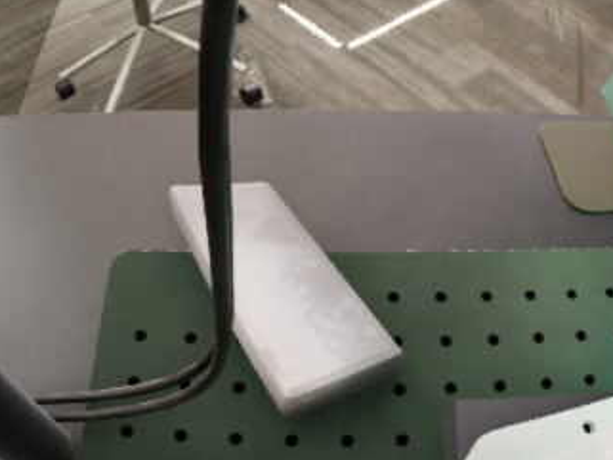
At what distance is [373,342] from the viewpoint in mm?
272

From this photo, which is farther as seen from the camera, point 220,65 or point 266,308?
point 266,308

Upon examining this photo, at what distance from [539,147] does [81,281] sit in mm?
305

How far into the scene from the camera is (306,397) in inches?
10.30

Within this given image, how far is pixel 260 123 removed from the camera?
40.4cm

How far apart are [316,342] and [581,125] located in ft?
0.875

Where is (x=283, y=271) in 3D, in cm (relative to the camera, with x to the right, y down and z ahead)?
(-1.1, 2.0, 29.2)

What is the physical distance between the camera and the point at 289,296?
284 mm

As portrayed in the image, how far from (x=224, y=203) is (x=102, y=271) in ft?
0.769

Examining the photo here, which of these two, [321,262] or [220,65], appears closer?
[220,65]

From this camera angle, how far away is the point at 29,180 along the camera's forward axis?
372mm

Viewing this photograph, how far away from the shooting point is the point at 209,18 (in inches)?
3.35

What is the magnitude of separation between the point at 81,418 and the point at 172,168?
0.576 feet

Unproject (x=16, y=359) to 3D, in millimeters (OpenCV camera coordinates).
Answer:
(-154, 72, 301)

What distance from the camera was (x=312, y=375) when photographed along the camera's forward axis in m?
0.263

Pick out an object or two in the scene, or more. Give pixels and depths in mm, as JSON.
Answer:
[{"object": "white rectangular block", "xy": [310, 302], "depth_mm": 283}]

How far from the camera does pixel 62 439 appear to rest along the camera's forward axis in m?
0.259

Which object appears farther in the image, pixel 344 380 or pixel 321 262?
pixel 321 262
